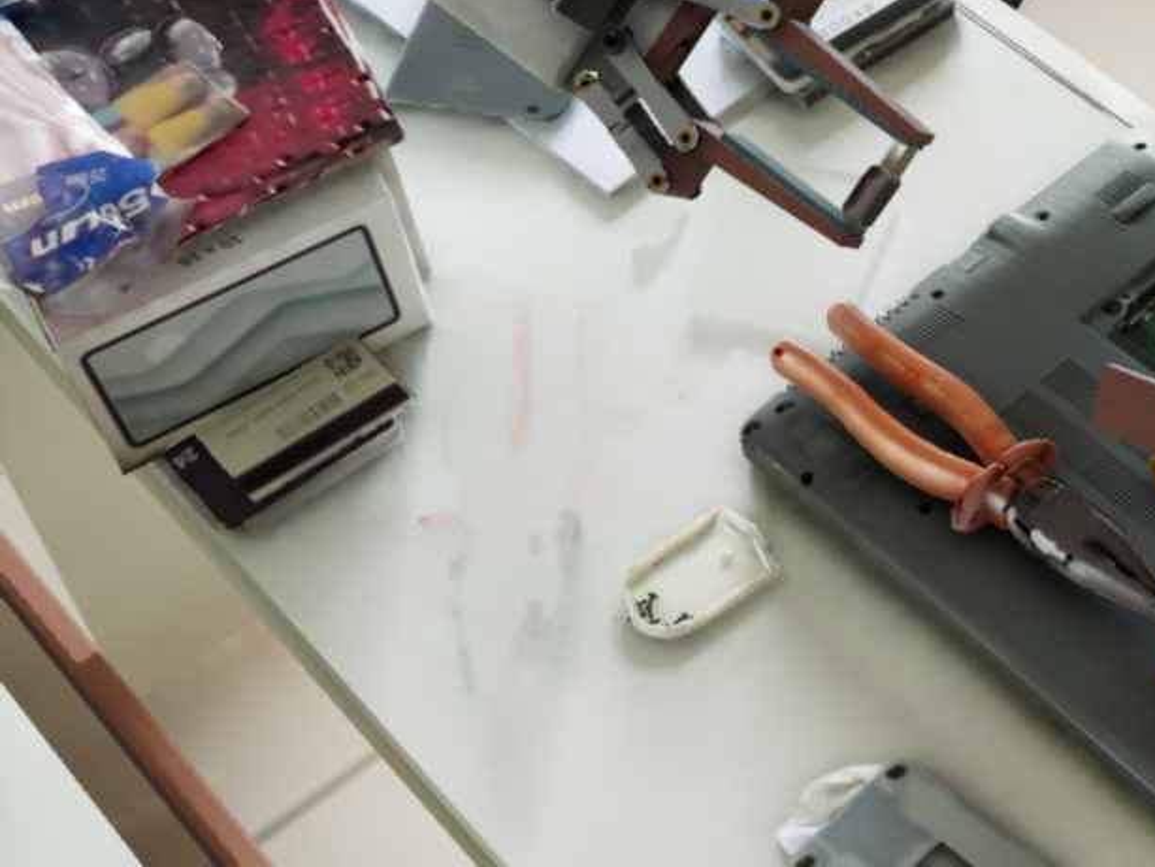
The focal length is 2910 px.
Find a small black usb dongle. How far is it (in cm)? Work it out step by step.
Pixel: (871, 200)
Opposite edges: (849, 225), (906, 145)
Span in pixels = sqrt((906 - 849)^2 + (225 - 145)^2) = 98 px
Physical span: about 3.4 cm
Distance = focal length * physical span / span in pixels = 2910 * 3.4 / 98 = 101.0 cm
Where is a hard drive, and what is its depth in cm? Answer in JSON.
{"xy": [931, 21], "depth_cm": 145.1}
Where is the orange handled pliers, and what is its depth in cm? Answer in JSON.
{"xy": [1016, 479], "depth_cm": 120.6}
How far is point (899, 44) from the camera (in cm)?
144.6
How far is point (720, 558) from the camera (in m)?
1.260
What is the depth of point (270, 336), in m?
1.329
